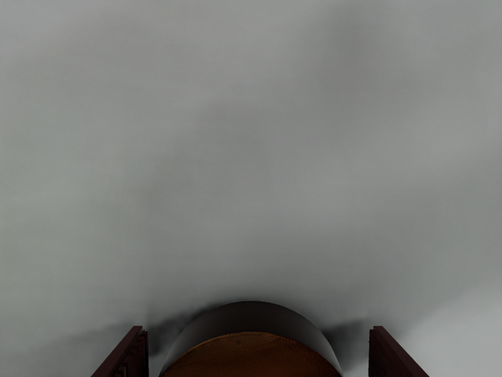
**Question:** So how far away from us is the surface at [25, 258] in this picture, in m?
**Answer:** 0.133

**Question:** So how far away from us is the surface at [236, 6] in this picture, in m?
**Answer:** 0.124

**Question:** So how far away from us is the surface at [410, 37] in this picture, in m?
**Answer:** 0.125

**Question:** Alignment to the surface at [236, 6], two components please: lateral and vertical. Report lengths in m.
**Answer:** left by 0.009, up by 0.143

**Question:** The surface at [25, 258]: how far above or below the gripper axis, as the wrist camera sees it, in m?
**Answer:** up by 0.037

